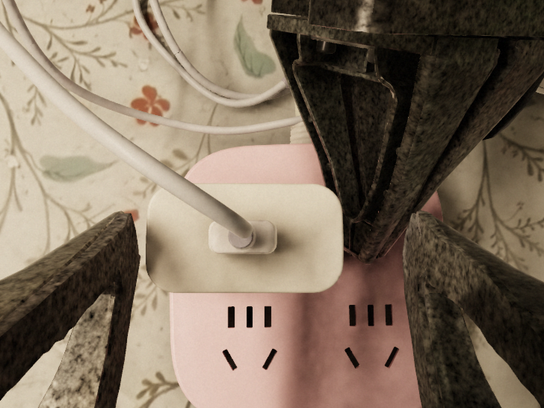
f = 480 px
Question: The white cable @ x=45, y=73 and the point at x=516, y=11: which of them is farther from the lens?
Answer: point at x=516, y=11

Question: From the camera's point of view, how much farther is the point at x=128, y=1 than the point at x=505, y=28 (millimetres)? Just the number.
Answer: 105

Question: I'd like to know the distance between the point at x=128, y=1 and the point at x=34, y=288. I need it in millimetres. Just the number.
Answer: 175

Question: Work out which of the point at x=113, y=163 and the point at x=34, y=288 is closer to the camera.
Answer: point at x=34, y=288

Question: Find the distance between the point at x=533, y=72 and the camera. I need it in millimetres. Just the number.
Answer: 124

